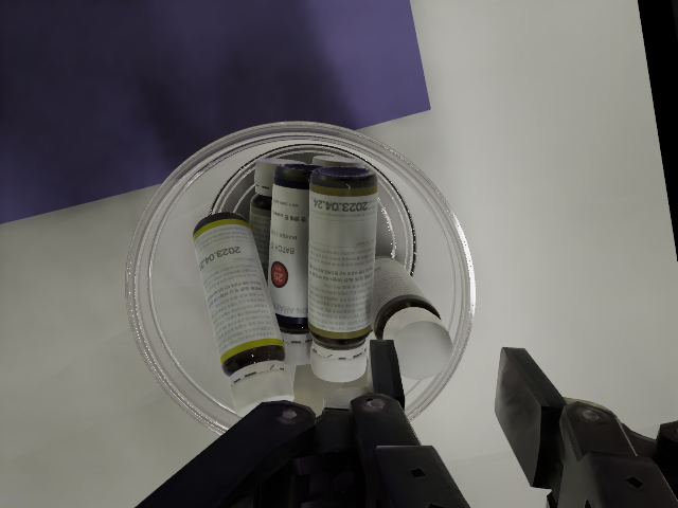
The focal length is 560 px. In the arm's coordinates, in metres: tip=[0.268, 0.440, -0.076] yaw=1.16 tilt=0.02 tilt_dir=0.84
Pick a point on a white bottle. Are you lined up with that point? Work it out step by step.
White bottle: at (247, 303)
Where the gripper would land: (432, 349)
Offset right in the picture ≈ -0.064 m
Offset up in the picture ≈ 0.005 m
Picture right, in the arm's axes = (cos(yaw), sin(yaw)) = (cos(1.16), sin(1.16)) = (0.399, 0.917)
Picture up, in the arm's axes = (-sin(yaw), cos(yaw)) = (-0.917, 0.399)
Move = offset right · picture right + offset up · picture up = -0.064 · (0.399, 0.917) + 0.005 · (-0.917, 0.399) = (-0.030, -0.057) m
Target = tip + move = (0.268, 0.440) + (-0.030, -0.057) = (0.238, 0.383) m
Length of the move = √((-0.030)² + (-0.057)²) = 0.064 m
Lined up (within 0.02 m)? 0.064 ≥ 0.02, so no
